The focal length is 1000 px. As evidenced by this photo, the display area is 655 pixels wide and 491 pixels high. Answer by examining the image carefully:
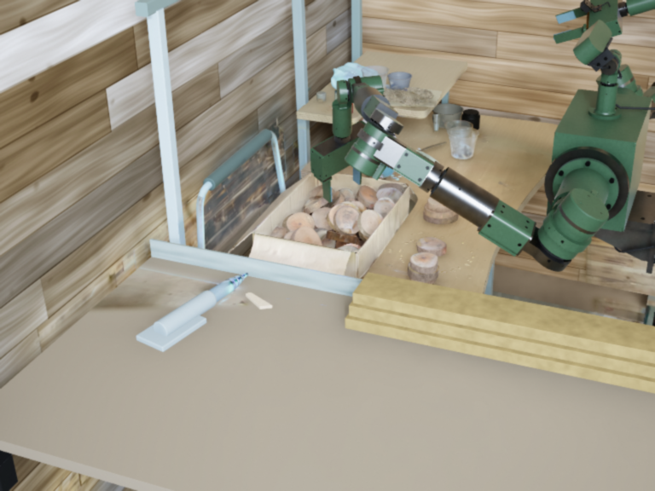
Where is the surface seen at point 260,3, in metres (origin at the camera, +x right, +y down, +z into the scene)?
(-0.174, -0.630, 2.596)

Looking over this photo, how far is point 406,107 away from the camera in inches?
107.00

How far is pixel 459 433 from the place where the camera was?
5.242 ft

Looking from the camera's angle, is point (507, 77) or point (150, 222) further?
point (507, 77)

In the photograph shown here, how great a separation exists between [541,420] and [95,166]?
1.017 m

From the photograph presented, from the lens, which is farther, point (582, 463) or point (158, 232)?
point (158, 232)

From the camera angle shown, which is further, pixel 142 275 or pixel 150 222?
pixel 150 222

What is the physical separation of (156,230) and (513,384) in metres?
0.962

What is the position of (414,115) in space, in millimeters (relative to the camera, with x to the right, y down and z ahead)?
(235, -353, 2703)

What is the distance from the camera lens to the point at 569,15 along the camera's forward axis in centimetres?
254.5

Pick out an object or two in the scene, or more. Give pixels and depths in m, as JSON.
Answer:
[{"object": "wooden disc", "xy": [420, 263], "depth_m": 2.210}]

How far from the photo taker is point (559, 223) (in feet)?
5.950

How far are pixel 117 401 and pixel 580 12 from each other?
5.138 feet

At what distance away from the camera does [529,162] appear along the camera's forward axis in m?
2.808

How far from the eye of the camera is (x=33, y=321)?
192.0 cm

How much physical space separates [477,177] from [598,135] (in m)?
0.737

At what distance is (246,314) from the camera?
6.303 feet

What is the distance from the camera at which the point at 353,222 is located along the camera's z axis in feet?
7.834
